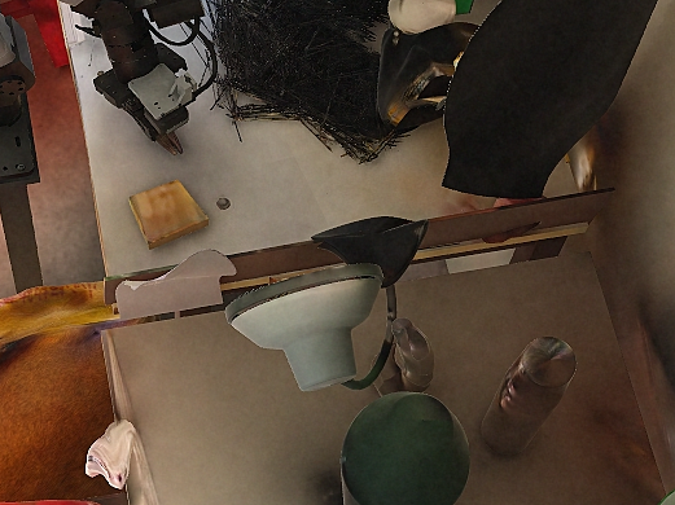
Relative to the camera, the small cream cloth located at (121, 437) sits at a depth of 1.9 m.
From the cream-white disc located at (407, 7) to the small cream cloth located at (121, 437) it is 0.6 m.
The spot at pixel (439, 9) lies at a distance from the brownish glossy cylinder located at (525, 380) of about 0.6 m.
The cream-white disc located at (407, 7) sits 2.0 m from the camera.
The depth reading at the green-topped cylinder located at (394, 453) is 1.7 m.
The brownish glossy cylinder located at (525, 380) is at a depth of 1.7 m.
